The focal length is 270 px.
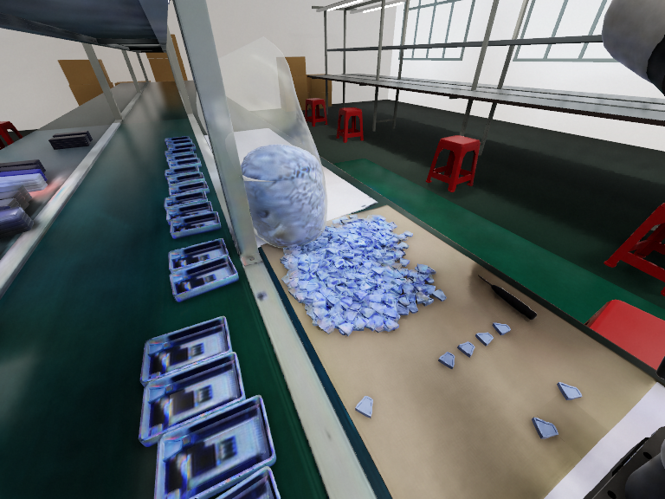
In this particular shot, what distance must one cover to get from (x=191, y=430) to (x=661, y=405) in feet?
1.834

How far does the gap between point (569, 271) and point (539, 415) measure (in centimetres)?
192.3

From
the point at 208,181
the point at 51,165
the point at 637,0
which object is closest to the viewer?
the point at 637,0

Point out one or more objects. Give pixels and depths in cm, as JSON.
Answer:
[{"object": "brown cardboard sheet", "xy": [469, 422], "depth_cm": 31.3}, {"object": "tray", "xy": [186, 460], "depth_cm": 28.9}]

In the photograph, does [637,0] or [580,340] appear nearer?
[637,0]

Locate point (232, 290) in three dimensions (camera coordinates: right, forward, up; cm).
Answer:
(-18.7, 50.2, -7.7)

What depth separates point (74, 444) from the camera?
30.4 centimetres

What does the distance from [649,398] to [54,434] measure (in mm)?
716

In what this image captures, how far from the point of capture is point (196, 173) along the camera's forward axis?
3.151 feet

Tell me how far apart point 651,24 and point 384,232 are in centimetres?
47.2

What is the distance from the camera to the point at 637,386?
0.344 m

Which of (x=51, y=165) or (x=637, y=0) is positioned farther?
(x=51, y=165)

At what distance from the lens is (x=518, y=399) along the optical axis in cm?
33.2

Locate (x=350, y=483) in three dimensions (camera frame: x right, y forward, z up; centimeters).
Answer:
(1.8, 26.6, -23.2)

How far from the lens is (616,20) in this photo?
0.197 m

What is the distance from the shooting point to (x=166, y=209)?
0.746 meters

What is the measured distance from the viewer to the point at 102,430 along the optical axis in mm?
315

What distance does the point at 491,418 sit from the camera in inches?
12.42
